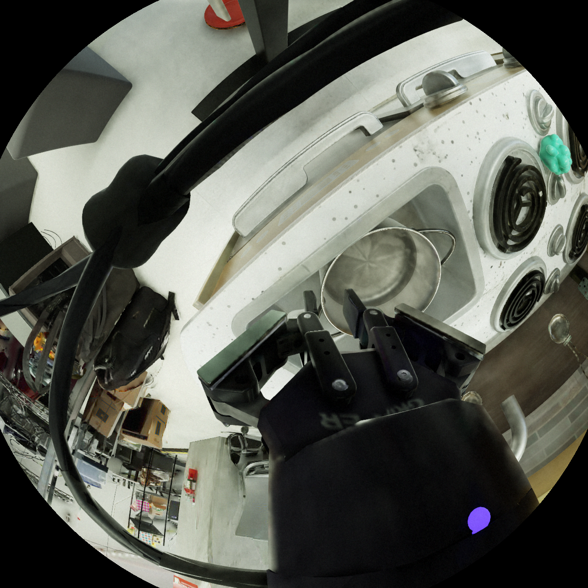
**Could you figure out which of the oven knob near (431, 83) and the backpack near (148, 324) is farther away?**
backpack

**Depth of the open carton near (146, 425) from the viewer? In mm, please. Leave out the unit.**
1293

**Tell me the distance between the open carton near (146, 425) and the point at (57, 324). In mm, please. Leave out the unit.**
1384

**What distance is there between the tap spout near (512, 409) and the backpack near (148, 324)? In mm, please. Leave out the unit.**
1049

**delta depth the point at (224, 222) vs the point at (160, 203)? In mm, please. Leave out the unit.**
684

